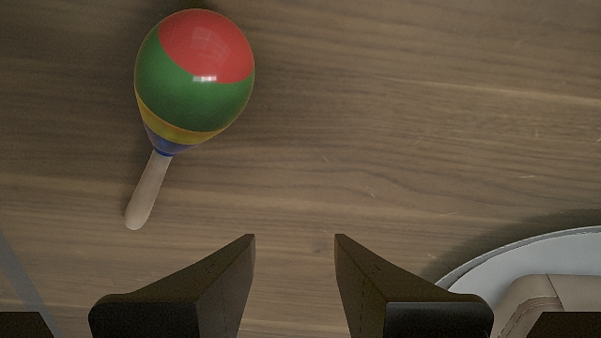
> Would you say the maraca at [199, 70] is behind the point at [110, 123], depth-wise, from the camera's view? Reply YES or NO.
NO
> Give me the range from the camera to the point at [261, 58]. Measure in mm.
roughly 238mm
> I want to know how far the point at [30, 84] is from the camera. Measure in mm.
roughly 254mm
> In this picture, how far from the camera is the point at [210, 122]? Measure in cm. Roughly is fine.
roughly 20cm
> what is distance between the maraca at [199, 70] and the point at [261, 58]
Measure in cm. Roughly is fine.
roughly 6cm
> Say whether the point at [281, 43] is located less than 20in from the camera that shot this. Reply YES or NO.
YES
